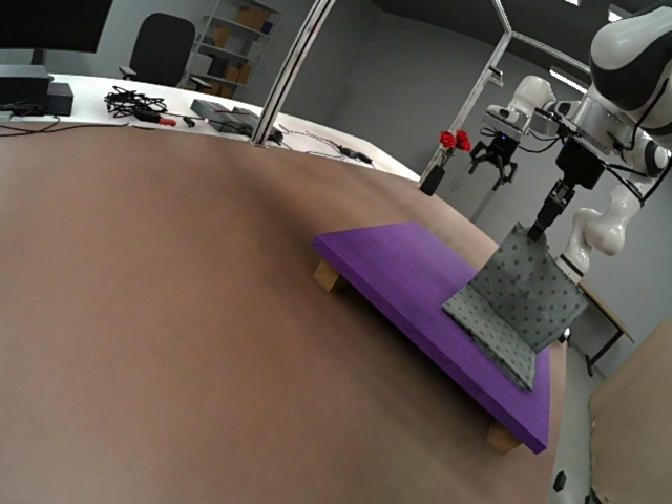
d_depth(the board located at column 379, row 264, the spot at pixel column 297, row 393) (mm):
167
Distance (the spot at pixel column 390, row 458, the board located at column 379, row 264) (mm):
287
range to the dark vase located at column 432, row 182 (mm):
1585
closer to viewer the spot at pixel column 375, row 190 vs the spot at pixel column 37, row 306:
spot at pixel column 37, row 306
